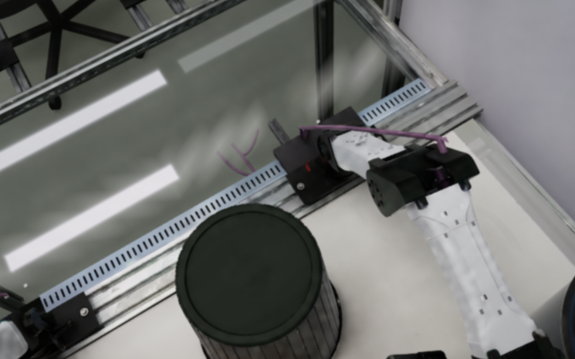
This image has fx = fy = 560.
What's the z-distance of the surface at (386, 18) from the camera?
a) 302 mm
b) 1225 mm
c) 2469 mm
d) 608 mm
b
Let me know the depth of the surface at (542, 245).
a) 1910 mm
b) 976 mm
b
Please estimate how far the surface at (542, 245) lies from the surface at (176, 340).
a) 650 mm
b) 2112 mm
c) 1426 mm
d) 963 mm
a
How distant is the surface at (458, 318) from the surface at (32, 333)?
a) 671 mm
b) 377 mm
a
